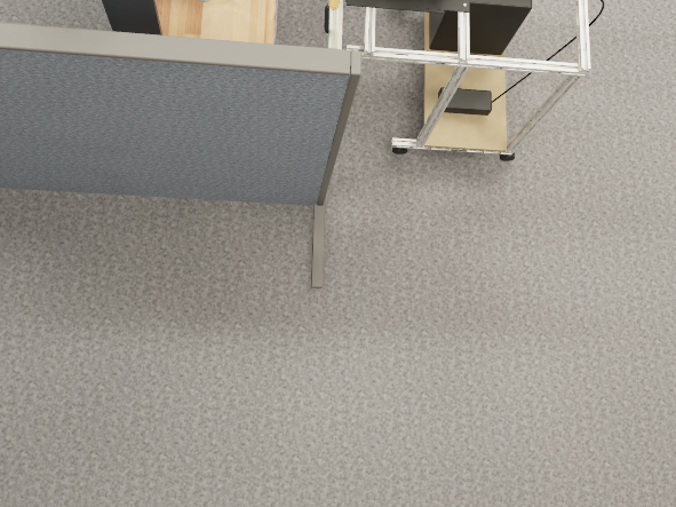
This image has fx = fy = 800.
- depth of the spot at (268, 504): 1.96 m
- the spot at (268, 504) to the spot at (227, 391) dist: 0.29 m
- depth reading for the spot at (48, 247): 2.04 m
